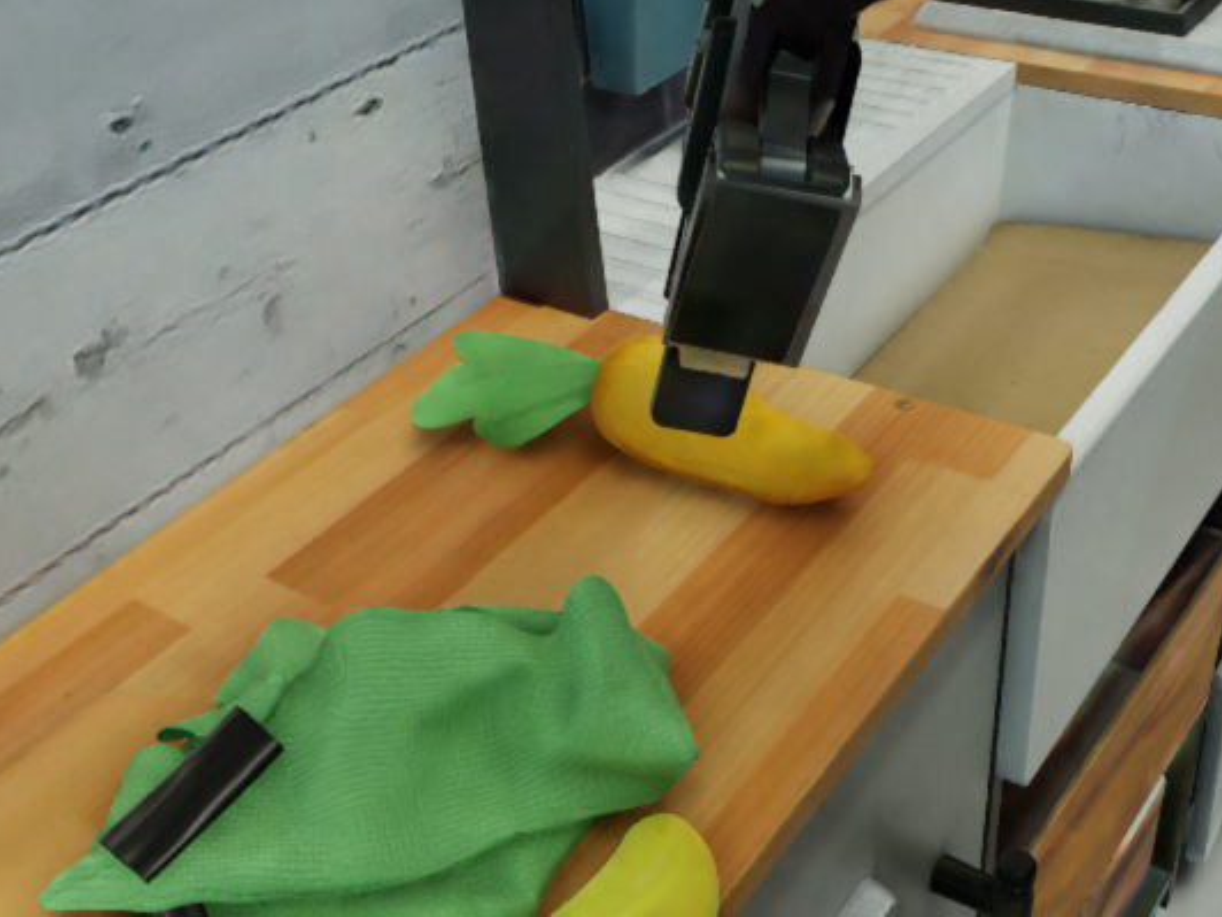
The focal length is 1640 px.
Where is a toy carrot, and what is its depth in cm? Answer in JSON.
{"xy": [538, 384], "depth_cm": 57.8}
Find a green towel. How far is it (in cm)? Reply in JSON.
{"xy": [382, 810], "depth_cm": 41.6}
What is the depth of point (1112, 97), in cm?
84.2
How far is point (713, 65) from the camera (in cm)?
35.9
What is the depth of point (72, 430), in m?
0.52
